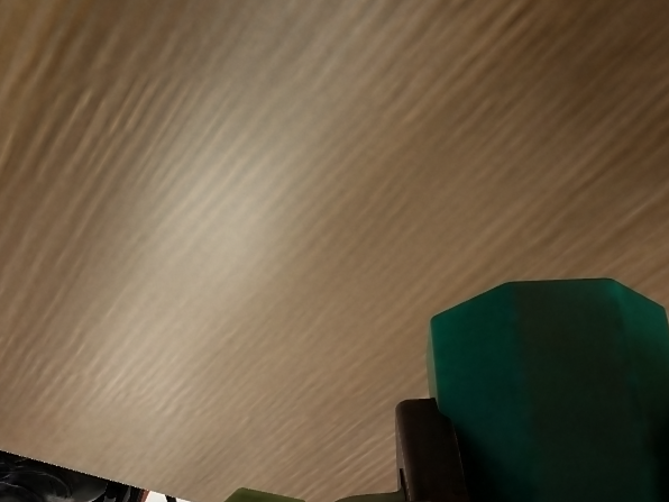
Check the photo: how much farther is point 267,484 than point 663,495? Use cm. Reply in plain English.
Estimated 23.3 cm.
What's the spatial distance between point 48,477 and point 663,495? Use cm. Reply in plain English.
About 141.1 cm apart.
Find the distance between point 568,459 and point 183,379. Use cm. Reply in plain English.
Approximately 19.1 cm.
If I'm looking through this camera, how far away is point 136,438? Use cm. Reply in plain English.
The camera is 35.0 cm from point 136,438.
